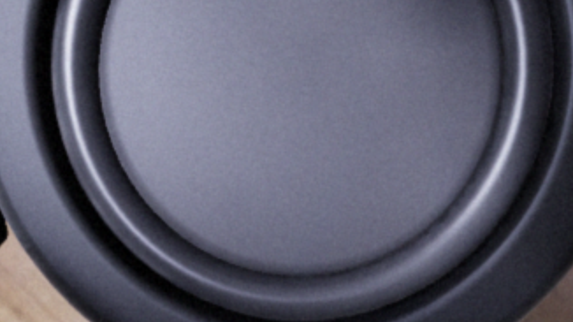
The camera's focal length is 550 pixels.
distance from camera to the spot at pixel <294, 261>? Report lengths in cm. approximately 6.3 cm
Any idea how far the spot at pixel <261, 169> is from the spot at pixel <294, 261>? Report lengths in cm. approximately 1.1 cm
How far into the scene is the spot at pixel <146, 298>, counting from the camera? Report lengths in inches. approximately 2.5 in
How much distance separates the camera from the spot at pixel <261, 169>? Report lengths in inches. approximately 2.4 in
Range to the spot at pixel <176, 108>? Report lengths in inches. approximately 2.4 in
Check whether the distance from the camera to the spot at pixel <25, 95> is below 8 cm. yes
